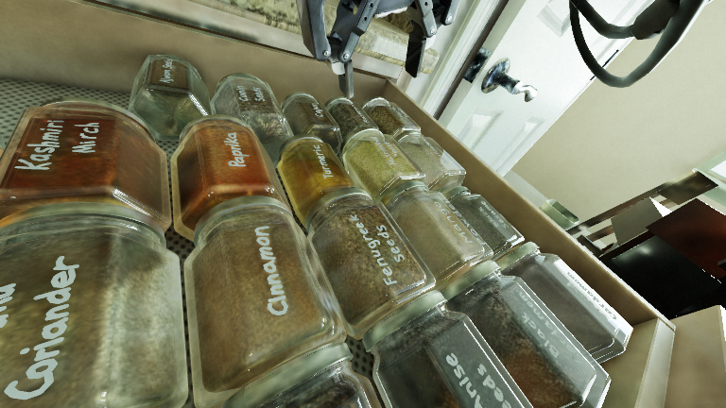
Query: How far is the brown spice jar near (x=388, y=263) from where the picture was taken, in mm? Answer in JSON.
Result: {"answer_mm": 153}
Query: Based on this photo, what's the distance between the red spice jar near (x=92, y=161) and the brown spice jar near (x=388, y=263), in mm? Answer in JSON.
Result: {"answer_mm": 175}
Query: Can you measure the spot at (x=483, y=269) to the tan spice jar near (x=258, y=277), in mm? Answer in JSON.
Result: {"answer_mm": 163}
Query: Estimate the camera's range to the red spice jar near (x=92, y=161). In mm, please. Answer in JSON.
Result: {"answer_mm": 127}
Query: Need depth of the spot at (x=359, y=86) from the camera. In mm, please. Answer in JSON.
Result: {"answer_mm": 417}
